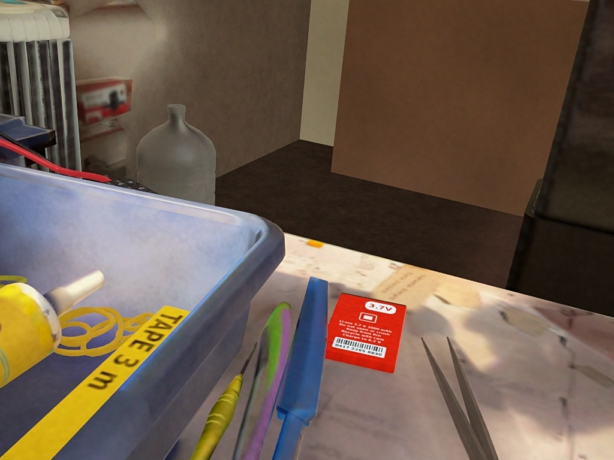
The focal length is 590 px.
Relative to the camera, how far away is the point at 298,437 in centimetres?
20.0

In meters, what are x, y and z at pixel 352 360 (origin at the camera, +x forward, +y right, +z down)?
(0.255, 0.020, 0.056)

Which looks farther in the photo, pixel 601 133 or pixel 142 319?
pixel 601 133

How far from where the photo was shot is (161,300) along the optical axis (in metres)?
0.265

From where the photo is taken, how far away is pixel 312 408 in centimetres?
21.1

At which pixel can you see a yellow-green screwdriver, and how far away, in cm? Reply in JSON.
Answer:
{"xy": [202, 450], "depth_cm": 19.6}

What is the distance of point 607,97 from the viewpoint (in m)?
0.550

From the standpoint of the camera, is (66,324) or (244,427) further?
(66,324)

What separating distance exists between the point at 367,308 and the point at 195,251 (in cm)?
9.1

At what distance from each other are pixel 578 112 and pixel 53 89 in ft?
3.606

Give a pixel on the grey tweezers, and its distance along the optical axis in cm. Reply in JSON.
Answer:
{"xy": [475, 435], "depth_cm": 21.6}

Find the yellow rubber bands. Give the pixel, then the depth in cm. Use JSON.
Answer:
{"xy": [65, 317], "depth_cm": 25.8}

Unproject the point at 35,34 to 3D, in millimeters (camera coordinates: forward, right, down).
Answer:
(1187, -546, -393)

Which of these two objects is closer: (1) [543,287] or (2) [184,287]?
(2) [184,287]

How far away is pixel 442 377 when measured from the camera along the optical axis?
9.73 inches

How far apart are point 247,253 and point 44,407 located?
0.093 metres

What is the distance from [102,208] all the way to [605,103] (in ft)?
1.588

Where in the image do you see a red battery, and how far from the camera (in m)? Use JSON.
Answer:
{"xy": [374, 327], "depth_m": 0.276}

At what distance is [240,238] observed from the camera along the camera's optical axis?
243 millimetres

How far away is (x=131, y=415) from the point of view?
0.444 ft

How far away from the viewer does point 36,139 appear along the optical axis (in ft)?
1.446
